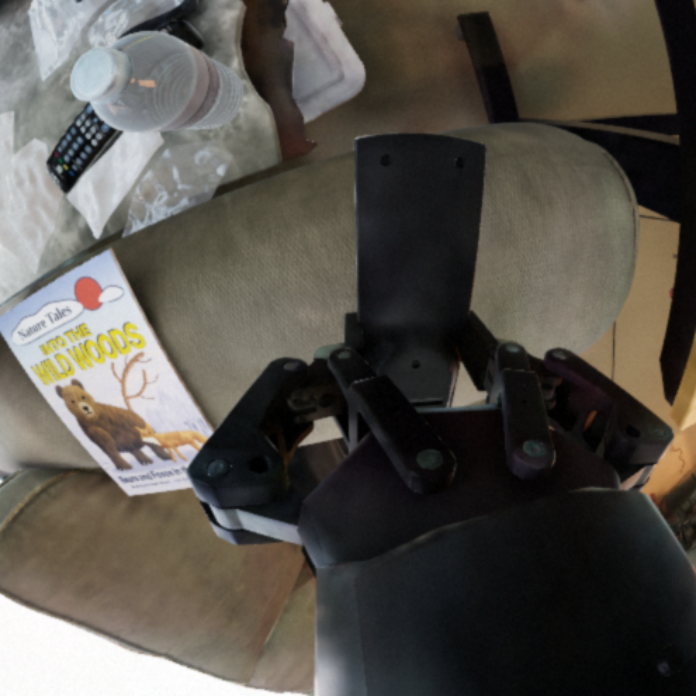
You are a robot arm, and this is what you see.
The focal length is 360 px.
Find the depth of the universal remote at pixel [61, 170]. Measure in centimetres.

25.3 cm

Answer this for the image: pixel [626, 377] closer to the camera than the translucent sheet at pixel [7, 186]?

no

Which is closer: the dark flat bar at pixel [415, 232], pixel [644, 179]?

the dark flat bar at pixel [415, 232]

